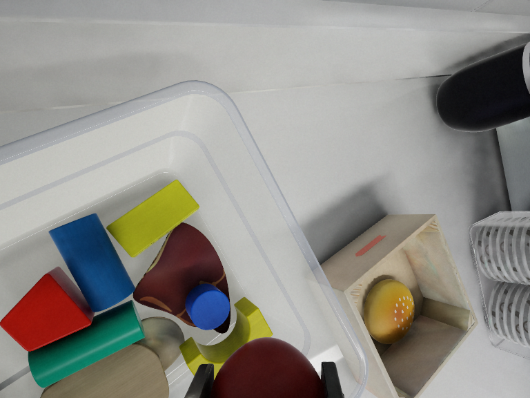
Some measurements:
Give the horizontal offset in the image from the fingertips to the toy blue cylinder at (205, 306). Report lengths in inches. Round it. Reply in plain English.
=> Probably 2 inches left.
What move in the plane at right angles to the fingers makes the tool tip face the toy yellow plank head-on? Report lengths in inches. Round it. Reply in plain English.
=> 3 inches left and 3 inches up, roughly.
Determine if the end effector, advanced 2.3 inches along its pointing direction, would still be short of the toy yellow plank.
=> Yes
The black tumbler at (497, 103), left or right of the fingertips, and how much? Report lengths in inches. Round it. Reply in plain English.
=> Looks like 10 inches right.
the toy red block relative to the jaws, all three axes please
Report lengths in inches. Round it. Reply in plain English.
=> I'd say 5 inches left, 1 inch up and 1 inch forward.
Up or down in my own frame, to aim at the blue cylinder at (100, 269)? Reply in plain English.
=> Up, as the camera sees it.
Which way is the blue cylinder at (100, 269) from the fingertips, left or right, and how far? Report lengths in inches. Round it. Reply in plain English.
=> Around 4 inches left.
